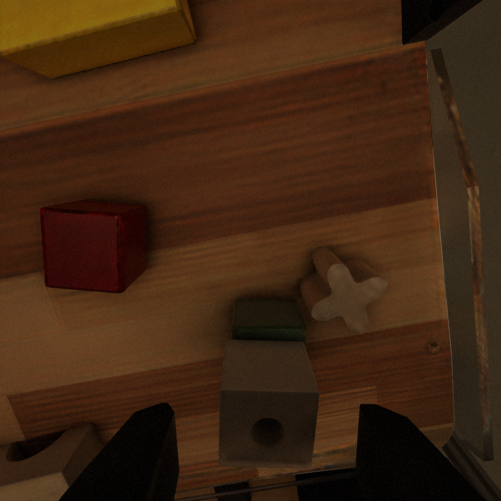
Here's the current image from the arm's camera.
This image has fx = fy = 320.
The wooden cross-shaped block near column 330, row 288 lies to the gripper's right.
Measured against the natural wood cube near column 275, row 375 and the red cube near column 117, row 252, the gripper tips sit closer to the natural wood cube.
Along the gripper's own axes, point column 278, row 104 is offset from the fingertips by 0 inches right, 4 inches up and 3 inches forward.
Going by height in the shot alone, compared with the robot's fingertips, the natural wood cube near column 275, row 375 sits higher.
